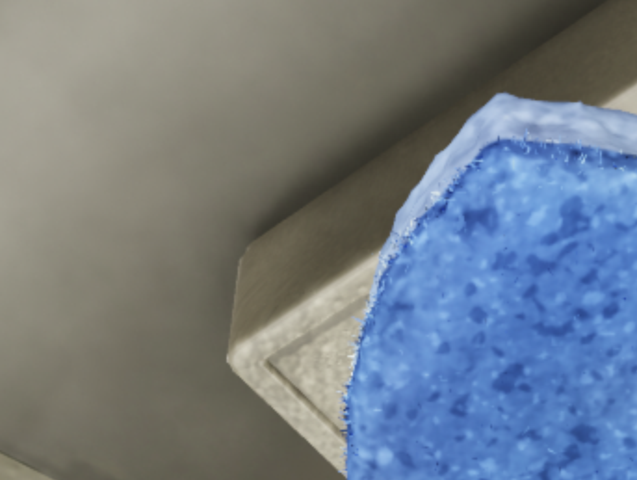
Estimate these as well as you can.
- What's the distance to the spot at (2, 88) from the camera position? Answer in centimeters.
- 24.0cm from the camera.
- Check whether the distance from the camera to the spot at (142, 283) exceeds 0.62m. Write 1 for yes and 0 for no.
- 0
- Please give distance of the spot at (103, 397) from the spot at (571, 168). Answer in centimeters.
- Just about 17.2cm.
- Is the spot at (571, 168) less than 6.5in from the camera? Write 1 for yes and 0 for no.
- 1
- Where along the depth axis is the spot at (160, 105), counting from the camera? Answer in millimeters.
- I'd estimate 240mm.
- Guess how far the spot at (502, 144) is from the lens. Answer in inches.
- 4.7in or so.
